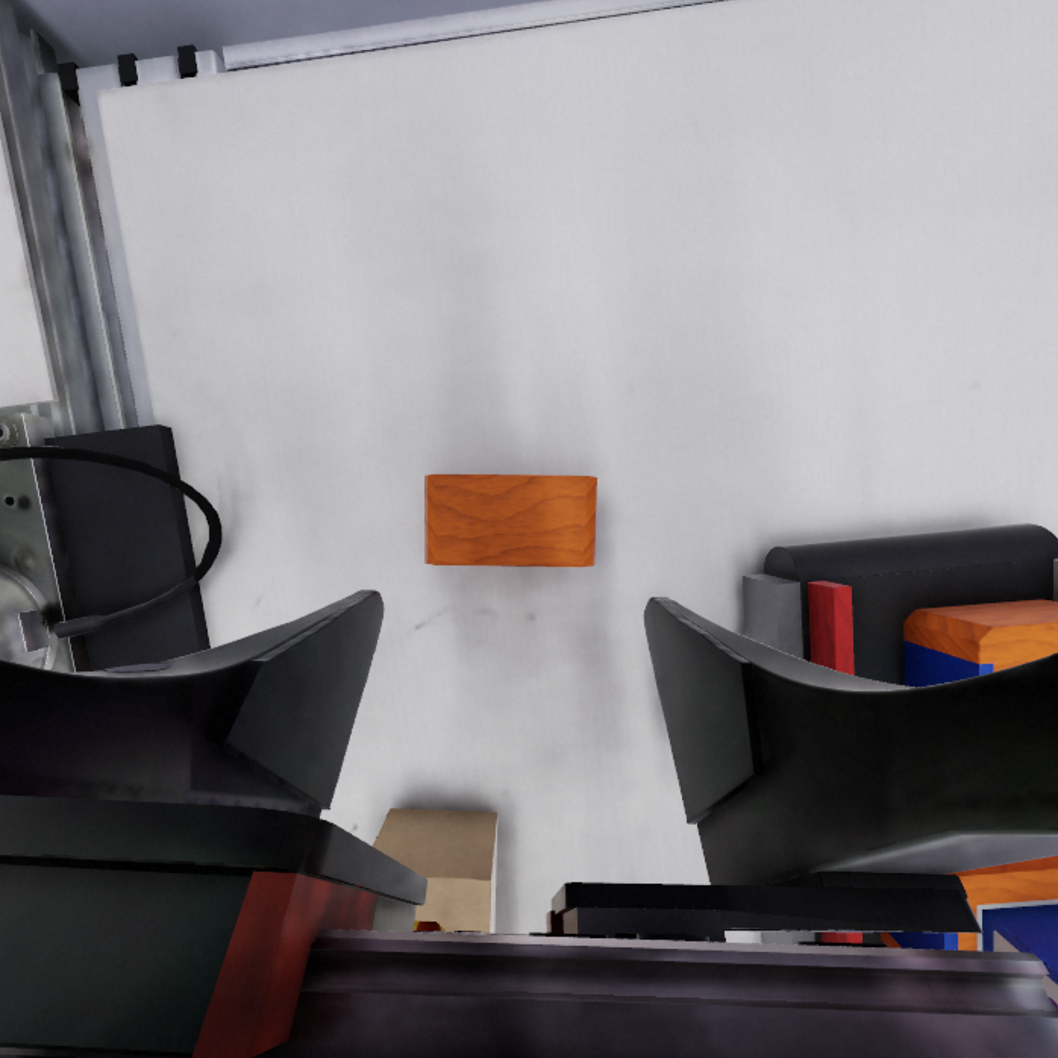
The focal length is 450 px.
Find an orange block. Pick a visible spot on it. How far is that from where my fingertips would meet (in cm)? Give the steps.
Where the fingertips would meet: at (513, 590), depth ≈ 14.5 cm
Orange block: at (520, 516), depth ≈ 15.7 cm
Forward = object depth - fingertip depth = 15.7 - 14.5 = 1.2 cm
Right of the fingertips ≈ 0.2 cm
Down from the fingertips ≈ -2.5 cm
Straight-line distance = √(forward² + right² + down²) = √(1.2² + 0.2² + (-2.5)²) = 2.8 cm
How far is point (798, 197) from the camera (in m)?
0.204
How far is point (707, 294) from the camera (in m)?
0.209
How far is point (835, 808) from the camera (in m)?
0.063
